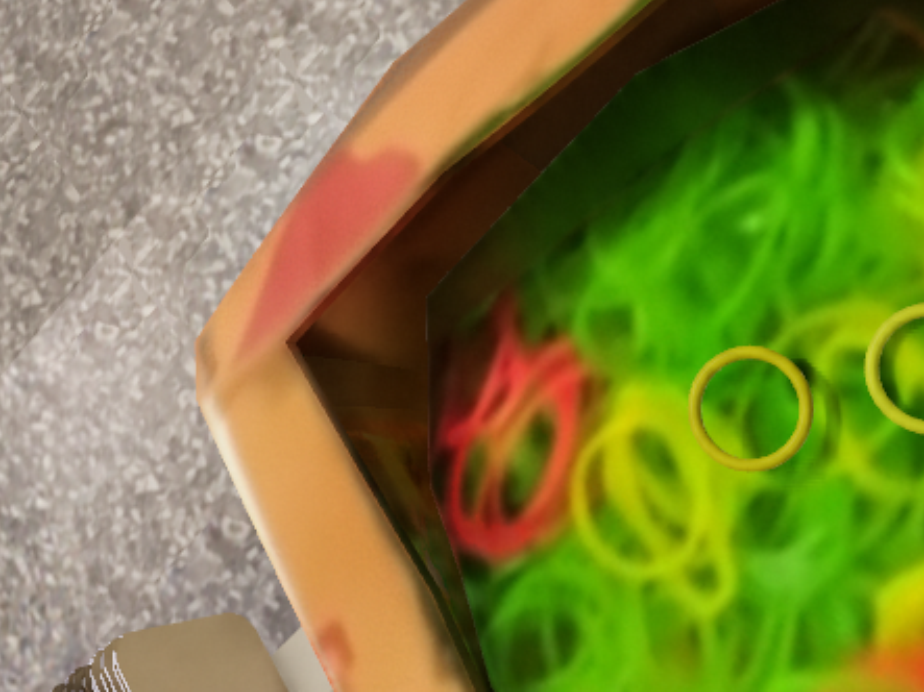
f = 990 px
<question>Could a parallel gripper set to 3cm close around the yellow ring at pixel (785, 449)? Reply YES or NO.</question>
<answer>YES</answer>
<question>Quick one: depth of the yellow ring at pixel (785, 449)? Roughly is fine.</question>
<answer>about 0.15m</answer>
